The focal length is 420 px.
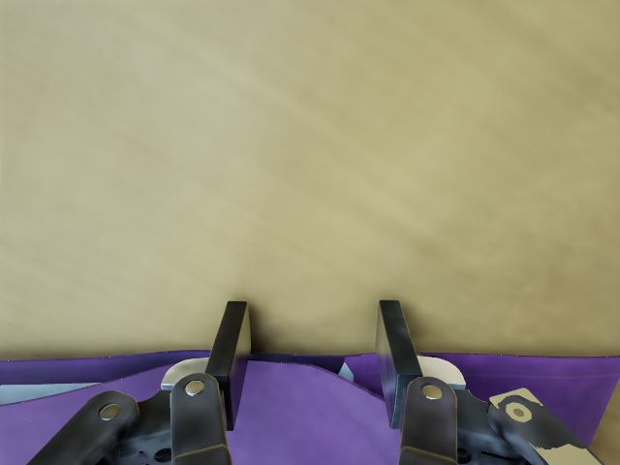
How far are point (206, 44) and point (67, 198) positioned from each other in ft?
0.215

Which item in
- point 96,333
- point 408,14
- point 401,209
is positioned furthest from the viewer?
point 96,333

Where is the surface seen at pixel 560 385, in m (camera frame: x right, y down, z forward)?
(0.095, 0.058, 0.157)

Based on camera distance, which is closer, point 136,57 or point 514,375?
point 136,57

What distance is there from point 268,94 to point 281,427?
127 millimetres

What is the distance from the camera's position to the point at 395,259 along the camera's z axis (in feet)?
0.459

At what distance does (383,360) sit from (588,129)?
0.093m

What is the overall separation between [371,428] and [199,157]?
4.62 inches

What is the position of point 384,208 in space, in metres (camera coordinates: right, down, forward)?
(0.024, -0.008, 0.132)

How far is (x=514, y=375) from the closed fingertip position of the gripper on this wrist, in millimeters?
78

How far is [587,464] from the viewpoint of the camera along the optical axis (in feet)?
0.282

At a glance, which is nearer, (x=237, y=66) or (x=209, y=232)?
(x=237, y=66)

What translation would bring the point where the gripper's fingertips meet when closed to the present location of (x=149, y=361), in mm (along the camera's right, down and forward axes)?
(-60, 15, 1)

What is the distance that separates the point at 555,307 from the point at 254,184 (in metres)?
0.114

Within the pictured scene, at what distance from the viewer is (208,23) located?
11.0 cm

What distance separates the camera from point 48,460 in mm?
87

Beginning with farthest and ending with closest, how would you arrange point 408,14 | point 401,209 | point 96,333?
point 96,333 → point 401,209 → point 408,14

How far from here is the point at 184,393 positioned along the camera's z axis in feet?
0.340

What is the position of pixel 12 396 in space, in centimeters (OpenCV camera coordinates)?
(-11.3, 6.2, 15.8)

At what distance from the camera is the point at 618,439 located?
17.7cm

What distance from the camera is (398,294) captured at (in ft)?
0.479

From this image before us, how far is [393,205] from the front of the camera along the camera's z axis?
0.132 metres

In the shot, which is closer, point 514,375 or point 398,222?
point 398,222

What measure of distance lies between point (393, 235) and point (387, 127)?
0.035m

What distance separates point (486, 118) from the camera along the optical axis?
120 mm

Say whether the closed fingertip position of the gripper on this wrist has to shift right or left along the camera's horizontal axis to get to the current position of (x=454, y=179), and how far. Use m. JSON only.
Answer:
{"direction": "right", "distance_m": 0.043}

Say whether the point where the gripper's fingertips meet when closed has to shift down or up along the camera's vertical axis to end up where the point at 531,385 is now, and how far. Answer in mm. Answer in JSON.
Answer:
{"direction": "down", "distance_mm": 25}
